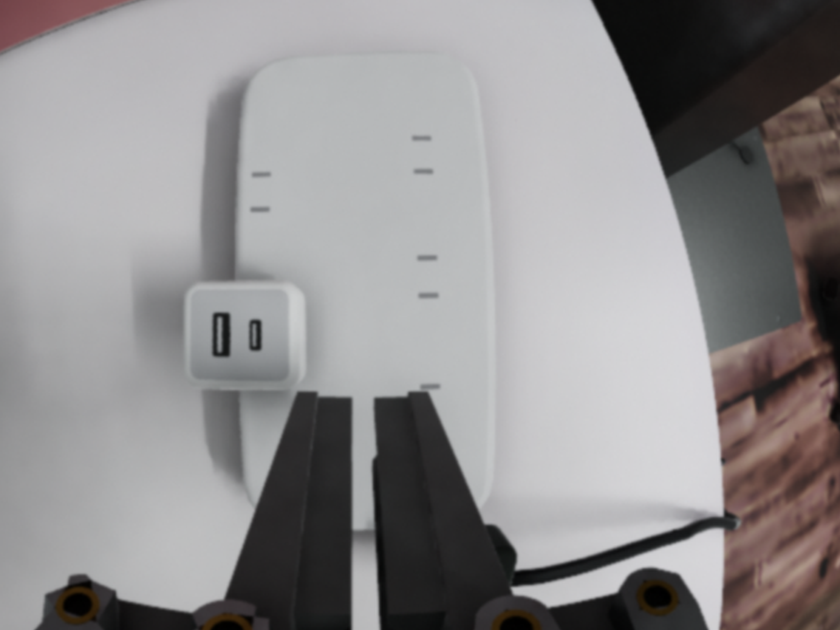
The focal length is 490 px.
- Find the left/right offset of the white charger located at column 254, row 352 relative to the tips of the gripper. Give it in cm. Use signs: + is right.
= -3.0
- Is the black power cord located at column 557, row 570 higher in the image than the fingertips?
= no
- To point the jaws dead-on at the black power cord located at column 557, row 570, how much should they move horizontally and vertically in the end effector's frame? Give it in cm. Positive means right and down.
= [6.7, 7.0]
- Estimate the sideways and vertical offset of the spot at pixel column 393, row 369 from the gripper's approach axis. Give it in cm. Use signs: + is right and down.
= [1.1, 1.0]
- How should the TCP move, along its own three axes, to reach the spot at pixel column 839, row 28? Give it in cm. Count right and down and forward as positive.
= [27.0, -14.9, 9.5]
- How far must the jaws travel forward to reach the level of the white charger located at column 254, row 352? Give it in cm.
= 3.2
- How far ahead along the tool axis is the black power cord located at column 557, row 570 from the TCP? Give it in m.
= 0.009
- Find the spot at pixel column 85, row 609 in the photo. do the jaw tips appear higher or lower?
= higher
